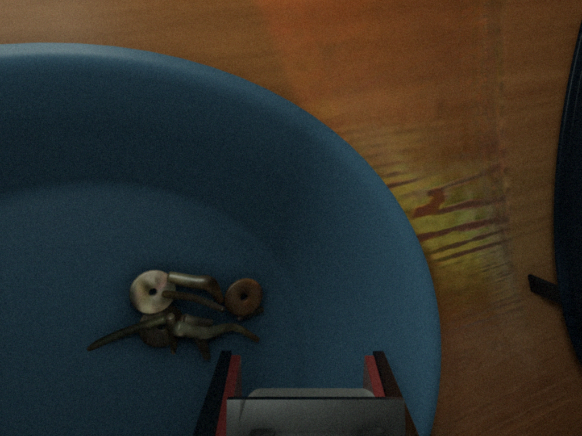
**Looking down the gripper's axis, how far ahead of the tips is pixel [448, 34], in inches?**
4.8 inches

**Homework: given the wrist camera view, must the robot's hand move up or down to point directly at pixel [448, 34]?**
up

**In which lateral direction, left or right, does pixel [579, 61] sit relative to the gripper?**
right

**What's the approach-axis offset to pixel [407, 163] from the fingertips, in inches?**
4.5 inches

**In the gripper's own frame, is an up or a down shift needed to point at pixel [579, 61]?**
up

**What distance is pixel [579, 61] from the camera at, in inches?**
10.5 inches

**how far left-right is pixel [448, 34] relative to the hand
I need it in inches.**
right by 2.9 inches

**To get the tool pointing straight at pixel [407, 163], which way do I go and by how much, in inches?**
right by 2.2 inches, up by 2.1 inches

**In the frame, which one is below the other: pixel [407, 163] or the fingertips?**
the fingertips

